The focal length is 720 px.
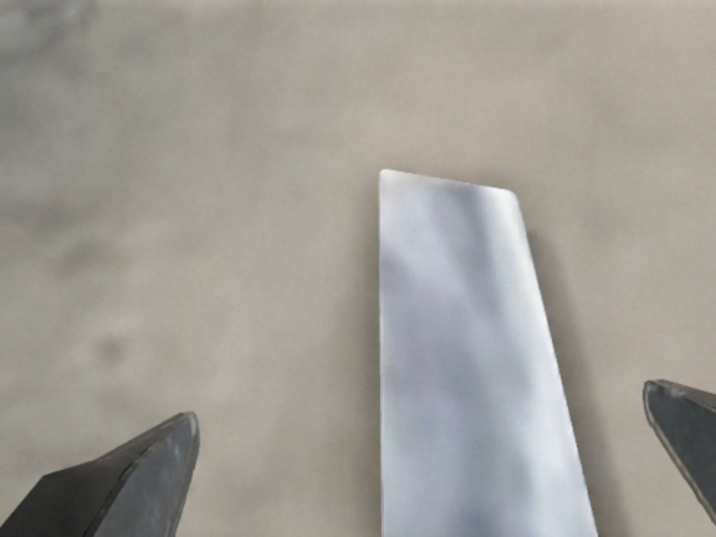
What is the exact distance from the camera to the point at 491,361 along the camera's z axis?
213mm

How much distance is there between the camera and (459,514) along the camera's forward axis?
19.5 cm

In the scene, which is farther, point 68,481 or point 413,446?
point 413,446

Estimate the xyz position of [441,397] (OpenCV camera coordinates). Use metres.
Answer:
(0.024, 0.037, 0.209)

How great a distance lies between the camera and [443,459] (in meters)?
0.202

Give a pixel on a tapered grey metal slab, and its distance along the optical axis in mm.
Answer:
(455, 254), 228 mm

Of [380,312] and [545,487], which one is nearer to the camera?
[545,487]

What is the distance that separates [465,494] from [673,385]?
0.090 meters

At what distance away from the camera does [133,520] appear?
0.306ft

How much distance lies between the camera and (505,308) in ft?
0.720

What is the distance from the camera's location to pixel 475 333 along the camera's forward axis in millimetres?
217

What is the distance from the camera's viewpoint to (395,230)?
9.21 inches

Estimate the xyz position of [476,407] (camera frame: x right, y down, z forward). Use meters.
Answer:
(0.034, 0.040, 0.208)

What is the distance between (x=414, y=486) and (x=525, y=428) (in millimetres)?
35

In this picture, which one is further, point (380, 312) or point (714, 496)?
point (380, 312)

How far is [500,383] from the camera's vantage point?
210 mm

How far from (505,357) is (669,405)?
0.095 m

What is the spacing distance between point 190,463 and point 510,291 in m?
0.127
